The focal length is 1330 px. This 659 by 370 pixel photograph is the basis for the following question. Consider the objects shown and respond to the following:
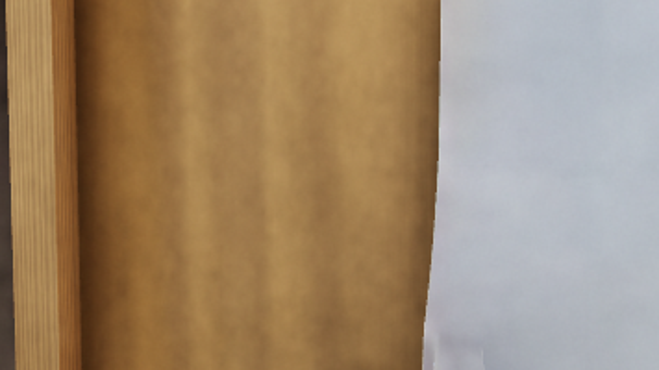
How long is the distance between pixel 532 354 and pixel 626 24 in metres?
0.061

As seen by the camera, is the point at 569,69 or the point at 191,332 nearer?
the point at 569,69

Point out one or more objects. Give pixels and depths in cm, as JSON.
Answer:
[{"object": "wooden tray wall", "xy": [49, 202], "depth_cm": 24.5}]

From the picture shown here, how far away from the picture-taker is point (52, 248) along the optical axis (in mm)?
246

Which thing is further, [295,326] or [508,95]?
[295,326]

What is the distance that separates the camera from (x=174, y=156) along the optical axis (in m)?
0.260

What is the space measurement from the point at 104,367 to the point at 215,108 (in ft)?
0.184

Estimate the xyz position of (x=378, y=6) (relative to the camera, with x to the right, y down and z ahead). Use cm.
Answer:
(0.9, -3.4, 25.5)

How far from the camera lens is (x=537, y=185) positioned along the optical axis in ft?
0.783

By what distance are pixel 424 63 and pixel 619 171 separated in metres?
0.044

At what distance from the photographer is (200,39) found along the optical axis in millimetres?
258

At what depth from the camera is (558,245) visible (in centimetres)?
23.6

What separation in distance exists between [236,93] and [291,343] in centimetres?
5.0

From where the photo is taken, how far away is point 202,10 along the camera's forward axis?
257mm

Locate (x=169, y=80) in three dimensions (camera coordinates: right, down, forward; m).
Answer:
(-0.031, -0.020, 0.259)

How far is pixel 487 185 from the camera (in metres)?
0.241

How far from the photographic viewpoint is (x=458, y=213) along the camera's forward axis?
0.790 feet

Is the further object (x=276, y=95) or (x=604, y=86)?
(x=276, y=95)
